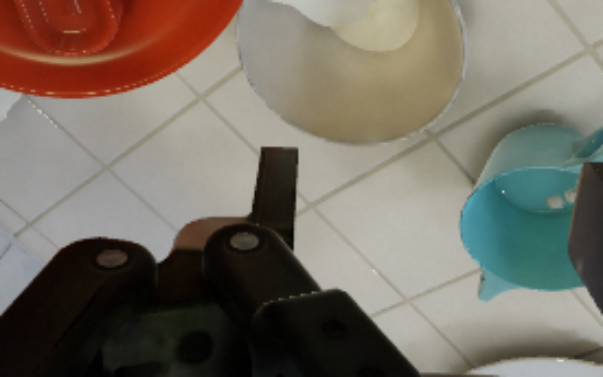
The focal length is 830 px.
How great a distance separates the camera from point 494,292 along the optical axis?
1.719ft

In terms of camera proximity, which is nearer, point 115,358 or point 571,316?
point 115,358

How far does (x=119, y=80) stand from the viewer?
25.7 centimetres

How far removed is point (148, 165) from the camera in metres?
0.62

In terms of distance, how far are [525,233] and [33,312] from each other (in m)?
0.47

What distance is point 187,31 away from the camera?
0.25 m

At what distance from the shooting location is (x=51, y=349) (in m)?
0.10

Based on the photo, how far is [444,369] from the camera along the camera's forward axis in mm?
681

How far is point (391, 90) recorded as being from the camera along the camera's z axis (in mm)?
490

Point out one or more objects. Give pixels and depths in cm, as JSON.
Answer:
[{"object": "blue cup", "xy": [512, 213], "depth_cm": 54.2}]

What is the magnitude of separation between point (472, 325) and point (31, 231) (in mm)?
369

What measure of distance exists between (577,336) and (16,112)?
0.45m

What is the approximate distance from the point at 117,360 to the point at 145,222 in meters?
0.55

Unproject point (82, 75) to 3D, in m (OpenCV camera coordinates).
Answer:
(-0.067, -0.035, 0.257)

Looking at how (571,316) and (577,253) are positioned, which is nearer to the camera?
(577,253)

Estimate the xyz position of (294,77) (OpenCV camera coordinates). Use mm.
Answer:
(-4, -66, 492)

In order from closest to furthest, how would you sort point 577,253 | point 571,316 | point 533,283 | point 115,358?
point 115,358 → point 577,253 → point 533,283 → point 571,316

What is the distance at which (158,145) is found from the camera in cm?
60.2
